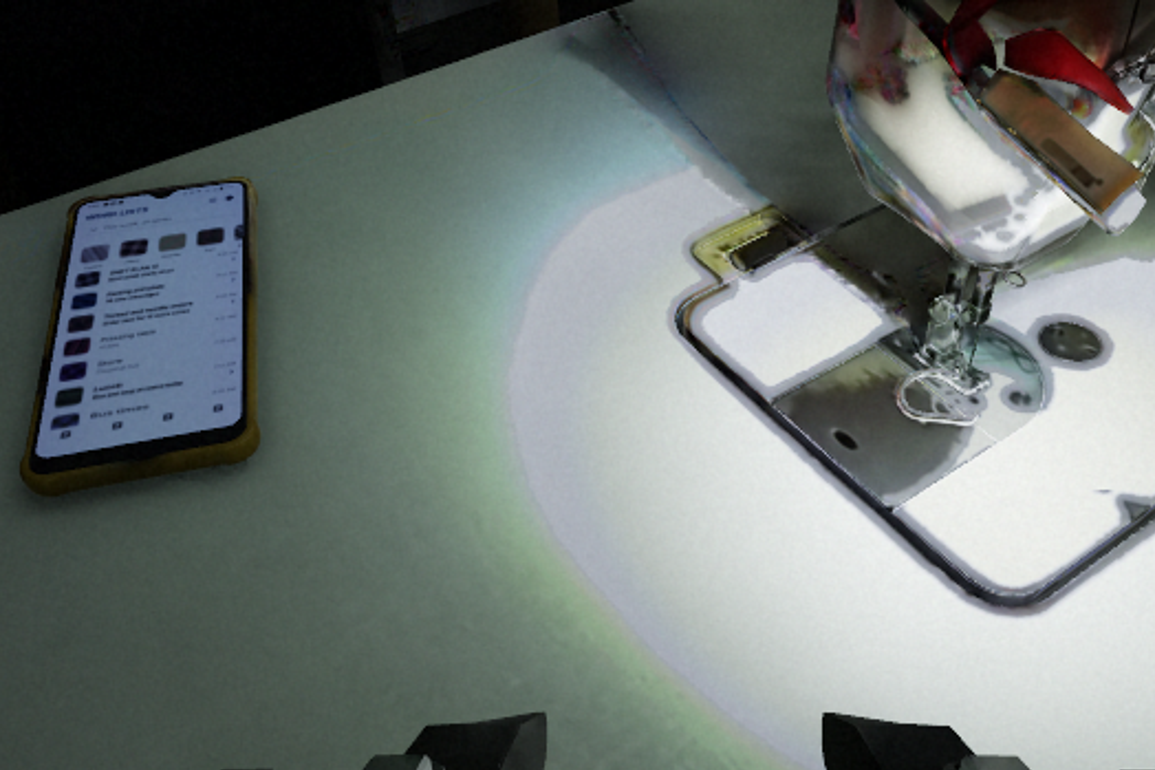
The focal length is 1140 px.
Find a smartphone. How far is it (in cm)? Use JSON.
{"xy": [106, 400], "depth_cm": 40.6}
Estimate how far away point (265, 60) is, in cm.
110.8
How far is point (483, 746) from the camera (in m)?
0.137
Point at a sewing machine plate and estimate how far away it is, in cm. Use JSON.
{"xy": [896, 473], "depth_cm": 39.4}
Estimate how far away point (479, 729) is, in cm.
14.5
